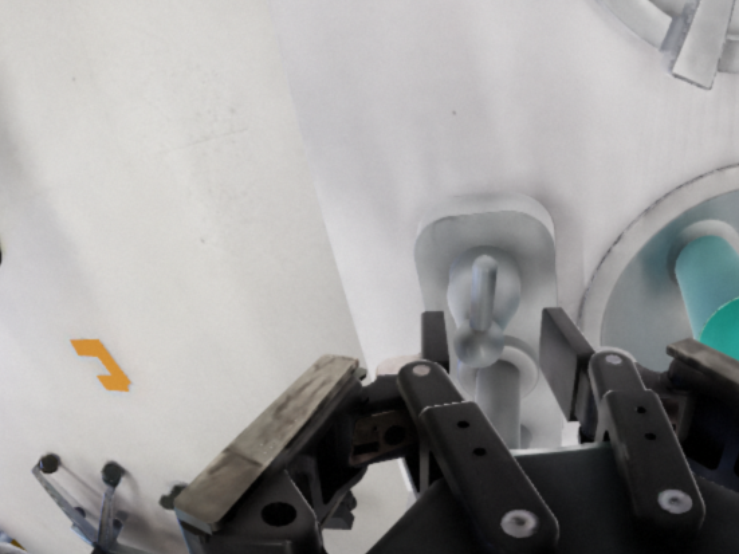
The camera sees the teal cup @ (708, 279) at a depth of twenty-two centimetres.
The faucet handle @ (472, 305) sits sixteen centimetres from the camera.
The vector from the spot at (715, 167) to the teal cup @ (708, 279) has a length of seven centimetres.
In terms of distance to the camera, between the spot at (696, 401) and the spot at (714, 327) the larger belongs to the spot at (714, 327).
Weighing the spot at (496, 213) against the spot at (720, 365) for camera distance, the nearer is the spot at (720, 365).
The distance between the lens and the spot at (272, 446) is nine centimetres.
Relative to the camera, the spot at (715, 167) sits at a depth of seventeen centimetres.
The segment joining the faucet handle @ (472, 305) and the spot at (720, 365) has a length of eight centimetres.
